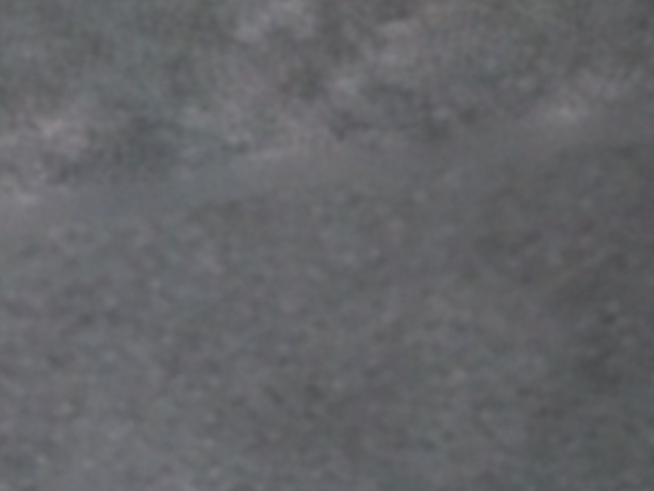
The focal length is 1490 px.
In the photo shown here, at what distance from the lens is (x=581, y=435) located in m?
0.335

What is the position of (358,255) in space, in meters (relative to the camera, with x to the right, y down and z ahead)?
(0.006, 0.002, 0.306)

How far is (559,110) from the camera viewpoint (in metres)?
0.288

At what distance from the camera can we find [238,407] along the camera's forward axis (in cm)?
32.8

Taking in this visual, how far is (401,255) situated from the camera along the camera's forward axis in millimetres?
306

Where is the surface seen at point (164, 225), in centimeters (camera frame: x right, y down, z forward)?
(-3.3, -0.4, 30.0)

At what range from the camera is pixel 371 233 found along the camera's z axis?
30.3 cm

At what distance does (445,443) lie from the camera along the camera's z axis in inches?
13.19

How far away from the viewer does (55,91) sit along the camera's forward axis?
282mm

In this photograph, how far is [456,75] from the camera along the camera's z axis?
0.929 feet

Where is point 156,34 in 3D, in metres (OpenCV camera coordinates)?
(-0.032, -0.039, 0.276)

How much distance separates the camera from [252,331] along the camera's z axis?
12.44 inches
